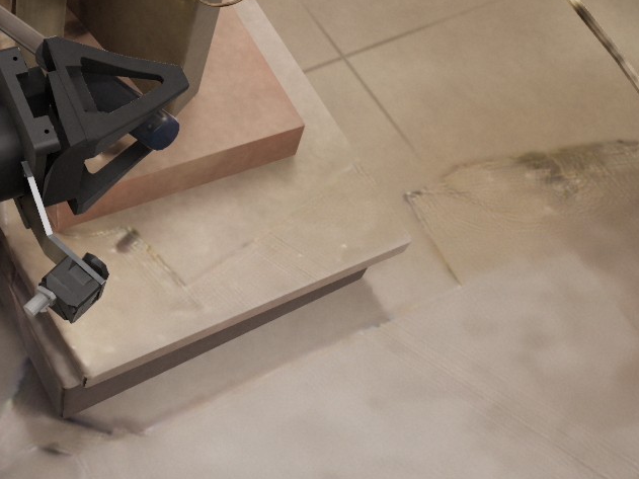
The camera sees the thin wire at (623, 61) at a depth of 27.7 inches.
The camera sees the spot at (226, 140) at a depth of 40.5 inches.
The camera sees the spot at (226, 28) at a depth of 43.3 inches.
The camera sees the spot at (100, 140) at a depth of 20.9 inches.
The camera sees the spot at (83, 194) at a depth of 23.5 inches.
